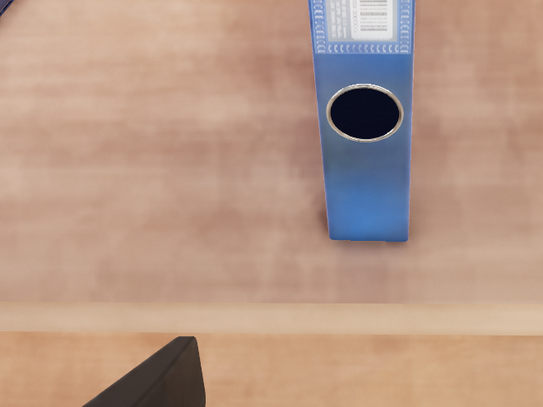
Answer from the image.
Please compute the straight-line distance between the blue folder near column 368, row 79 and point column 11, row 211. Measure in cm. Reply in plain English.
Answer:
It comes to 20.1 cm.
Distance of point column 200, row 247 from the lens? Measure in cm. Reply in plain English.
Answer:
The depth is 34.2 cm.
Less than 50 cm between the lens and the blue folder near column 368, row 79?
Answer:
yes
